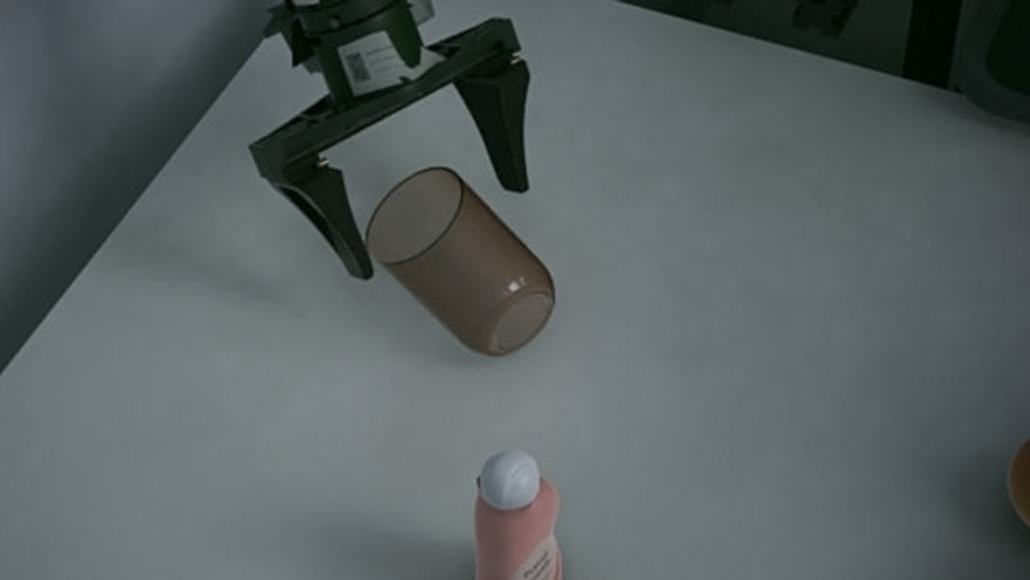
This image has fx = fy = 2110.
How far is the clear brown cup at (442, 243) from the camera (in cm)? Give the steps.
Real size ≈ 11.5 cm
Endpoints: (389, 190), (535, 337)
Size in the image = √((535 - 389)² + (337 - 190)²) = 207 px
Depth = focal length · real size / size in the image = 2110 · 11.5 / 207 = 117.2 cm
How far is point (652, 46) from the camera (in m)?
1.336
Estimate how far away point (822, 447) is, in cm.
112.4
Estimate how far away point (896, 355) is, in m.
1.162
